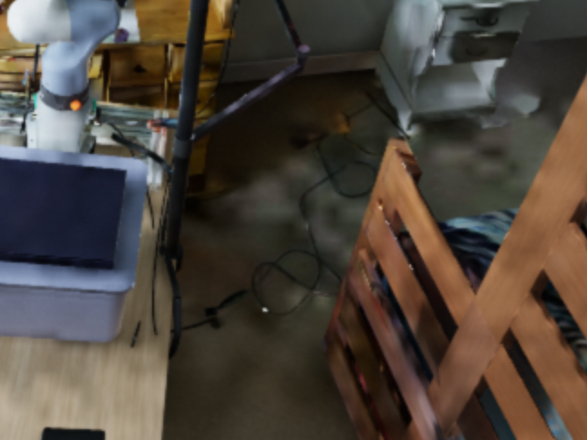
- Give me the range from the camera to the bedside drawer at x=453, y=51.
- 3.56 metres
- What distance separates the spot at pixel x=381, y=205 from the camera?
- 2.55 metres
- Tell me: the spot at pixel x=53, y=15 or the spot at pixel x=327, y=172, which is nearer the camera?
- The spot at pixel x=53, y=15
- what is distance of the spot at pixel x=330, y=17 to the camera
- 3.83 metres
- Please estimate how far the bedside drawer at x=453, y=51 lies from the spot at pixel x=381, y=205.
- 1.23 metres
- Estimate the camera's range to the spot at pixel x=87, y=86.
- 2.40 metres
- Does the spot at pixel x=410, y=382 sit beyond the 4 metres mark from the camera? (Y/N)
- N
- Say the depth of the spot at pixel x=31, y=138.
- 2.44 metres
